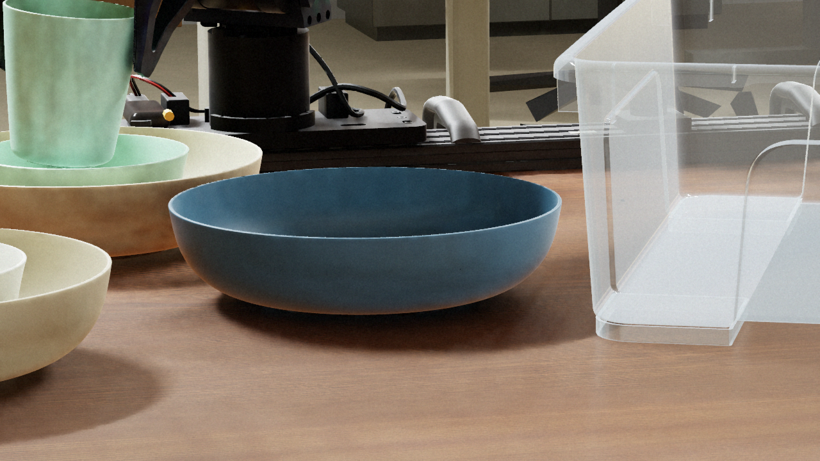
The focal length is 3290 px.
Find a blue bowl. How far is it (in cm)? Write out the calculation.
Pixel: (318, 262)
Opposite edges: (176, 242), (552, 242)
Span in pixels = 552 - 176 = 376 px
Real span ≈ 18.8 cm
Depth = focal length * real span / span in pixels = 3290 * 18.8 / 376 = 164.5 cm
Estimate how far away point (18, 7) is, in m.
1.817
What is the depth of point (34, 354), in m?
1.475
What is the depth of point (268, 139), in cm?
200.4
